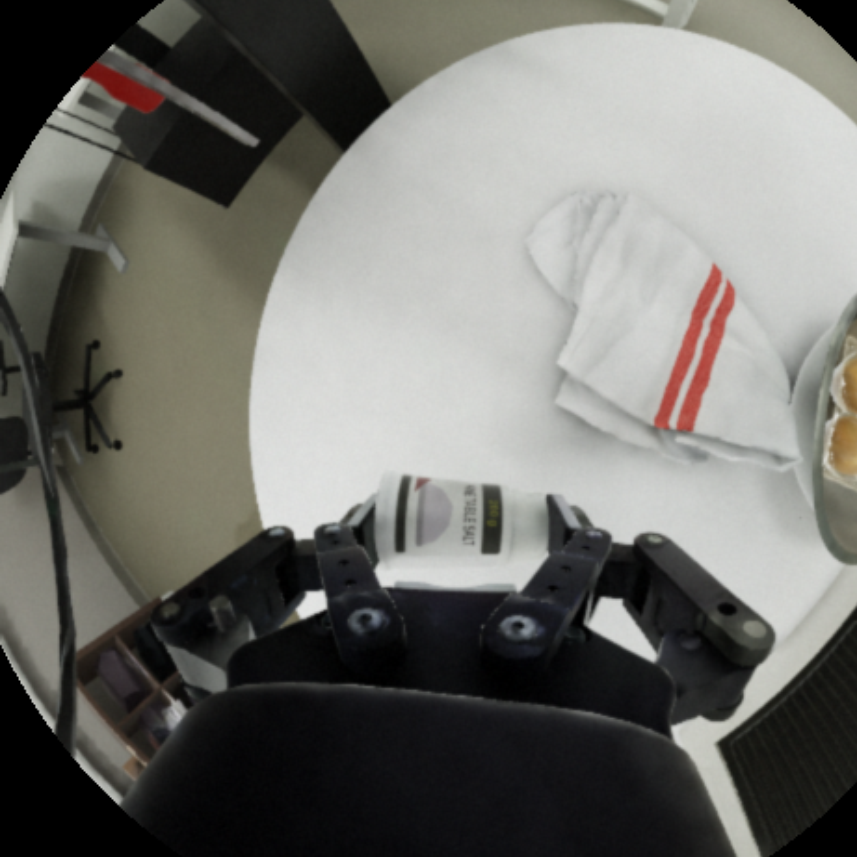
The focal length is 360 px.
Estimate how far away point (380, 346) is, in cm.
24.3
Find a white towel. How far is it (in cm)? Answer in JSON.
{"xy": [716, 389], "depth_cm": 16.9}
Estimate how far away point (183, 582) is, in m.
1.271
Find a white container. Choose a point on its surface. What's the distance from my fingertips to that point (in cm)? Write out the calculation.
Where the fingertips would meet: pixel (466, 512), depth ~ 15.7 cm
White container: pixel (443, 536), depth ~ 13.0 cm
Ahead = object depth - fingertip depth = 13.0 - 15.7 = -2.7 cm
Right of the fingertips ~ -0.8 cm
Down from the fingertips ~ 0.2 cm
Straight-line distance = sqrt(ahead**2 + right**2 + down**2) = sqrt((-2.7)**2 + (-0.8)**2 + 0.2**2) = 2.8 cm
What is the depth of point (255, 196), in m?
0.971
